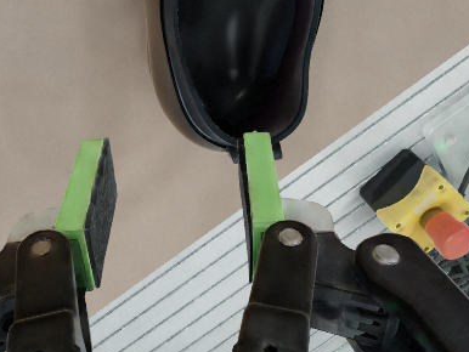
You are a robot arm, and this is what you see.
Operator: Q: in the end effector's frame, how should the end effector translate to align with point column 288, row 163?
Robot: 72 millimeters to the right, 126 millimeters down
Operator: Q: in the end effector's frame, how should the end effector translate to align with the emergency stop button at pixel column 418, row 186?
Robot: 234 millimeters to the right, 250 millimeters down
Operator: Along the approach direction, how far must the gripper still advance to reach the emergency stop button?
Robot: 287 millimeters
Operator: How much more must the gripper move forward for its fingers to be level with point column 288, row 163?
Robot: 162 millimeters
